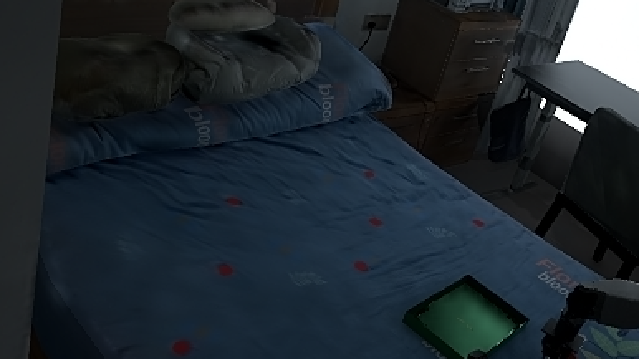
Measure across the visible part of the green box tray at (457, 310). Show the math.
Real size ≈ 23.6 cm
Opposite edges: (434, 294), (500, 349)
Size in pixels = √((500 - 434)² + (349 - 294)²) = 86 px
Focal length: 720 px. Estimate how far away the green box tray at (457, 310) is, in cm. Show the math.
Distance from the camera = focal length · real size / size in pixels = 720 · 23.6 / 86 = 197.6 cm
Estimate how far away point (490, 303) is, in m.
2.081
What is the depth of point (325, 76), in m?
2.819
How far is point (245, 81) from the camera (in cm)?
241.7
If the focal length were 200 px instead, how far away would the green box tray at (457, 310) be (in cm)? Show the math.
Distance from the camera = focal length · real size / size in pixels = 200 · 23.6 / 86 = 54.9 cm
